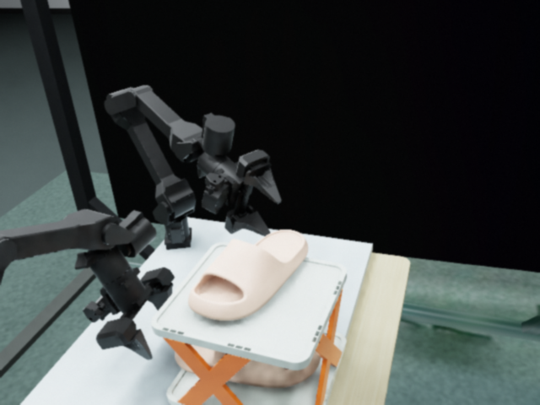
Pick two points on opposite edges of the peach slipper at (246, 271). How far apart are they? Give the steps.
True span ≈ 10.9 cm
Opposite edges: (222, 251), (274, 295)
Apparent span = √((274 − 222)² + (295 − 251)²) = 68 px
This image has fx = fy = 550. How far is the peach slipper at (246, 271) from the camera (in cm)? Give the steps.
Distance from the camera = focal length × true span ÷ apparent span = 550 × 10.9 ÷ 68 = 88.2 cm
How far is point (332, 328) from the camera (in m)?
0.89
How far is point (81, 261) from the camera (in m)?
0.90
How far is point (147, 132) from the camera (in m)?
1.27
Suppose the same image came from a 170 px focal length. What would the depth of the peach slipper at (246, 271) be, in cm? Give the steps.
Distance from the camera = focal length × true span ÷ apparent span = 170 × 10.9 ÷ 68 = 27.2 cm
